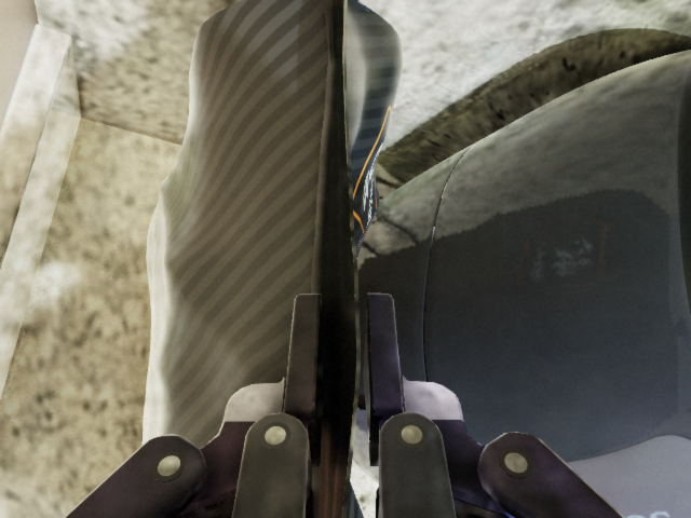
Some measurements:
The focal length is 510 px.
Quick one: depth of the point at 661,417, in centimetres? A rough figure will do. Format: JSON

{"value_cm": 19}

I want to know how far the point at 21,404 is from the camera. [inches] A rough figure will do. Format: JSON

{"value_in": 14}

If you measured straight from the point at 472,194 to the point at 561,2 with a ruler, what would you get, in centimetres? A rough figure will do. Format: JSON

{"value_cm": 11}

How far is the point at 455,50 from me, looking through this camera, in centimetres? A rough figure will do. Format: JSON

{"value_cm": 30}

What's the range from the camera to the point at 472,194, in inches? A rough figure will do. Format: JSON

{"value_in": 12}

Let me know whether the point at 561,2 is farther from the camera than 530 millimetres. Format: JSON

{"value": false}

